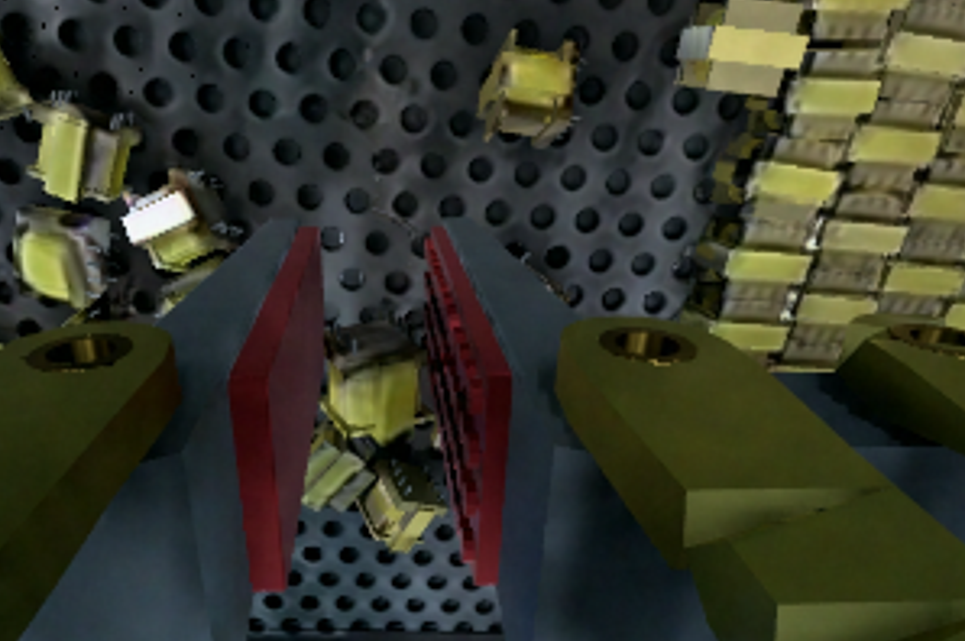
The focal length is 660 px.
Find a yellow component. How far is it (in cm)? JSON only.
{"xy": [817, 315], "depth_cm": 14.1}
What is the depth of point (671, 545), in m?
0.028
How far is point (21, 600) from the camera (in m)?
0.025
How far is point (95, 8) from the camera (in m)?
0.121
